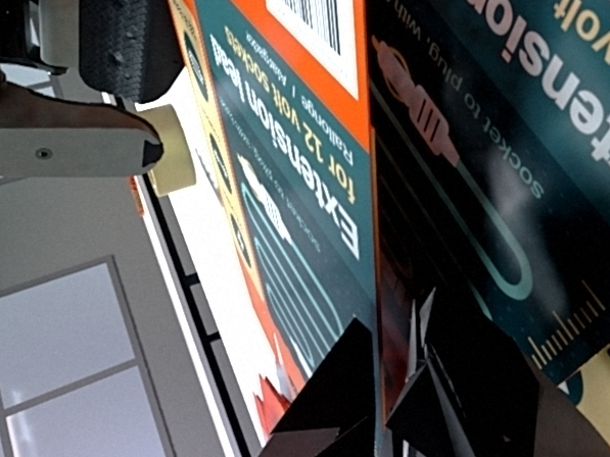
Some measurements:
farther-by the point at [279, 326] vs the point at [282, 446] ... 6.0 inches.
the point at [542, 12] camera range ... 3.6 inches.
the point at [526, 189] depth value ... 4.4 inches.
camera depth of the point at [510, 119] ... 4.3 inches.
estimated 3D distance, the point at [510, 119] to the point at [546, 433] ... 2.2 inches.
the point at [546, 433] depth from viewpoint ... 2.9 inches.
the point at [524, 81] distance from viewpoint ... 4.0 inches.
